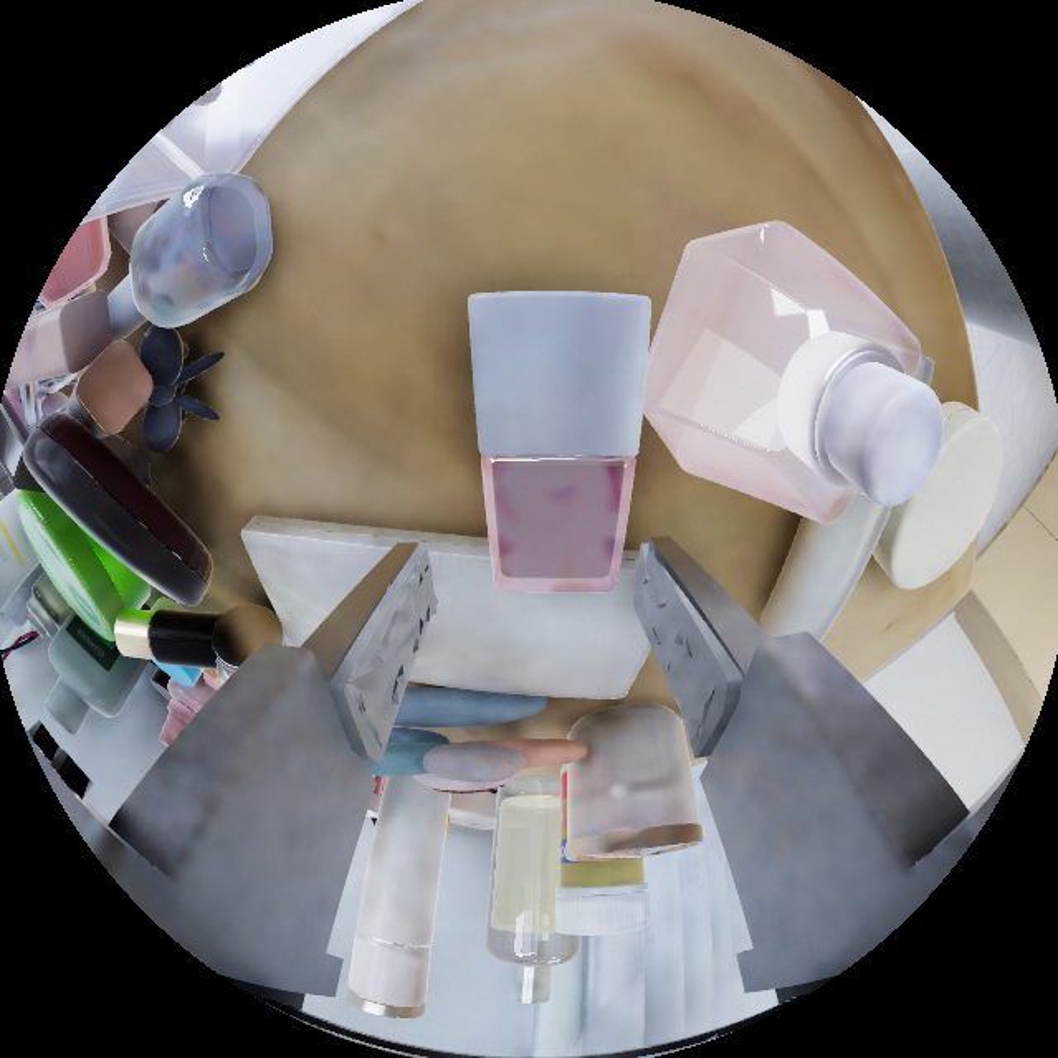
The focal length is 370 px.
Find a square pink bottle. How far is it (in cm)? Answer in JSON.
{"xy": [736, 407], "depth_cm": 4.5}
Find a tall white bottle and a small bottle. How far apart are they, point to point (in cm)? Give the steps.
Tall white bottle: pixel (424, 830), depth ≈ 16.2 cm
Small bottle: pixel (551, 549), depth ≈ 7.4 cm
Offset across the image ≈ 18.3 cm
Depth offset = 16.2 - 7.4 = 8.8 cm
Total distance = √(offset across the image² + depth offset²) = √(18.3² + 8.8²) = 20.3 cm
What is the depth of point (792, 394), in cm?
3.9
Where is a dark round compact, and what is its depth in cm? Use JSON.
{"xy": [187, 577], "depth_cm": 8.0}
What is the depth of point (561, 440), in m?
0.06
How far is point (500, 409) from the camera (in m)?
0.06
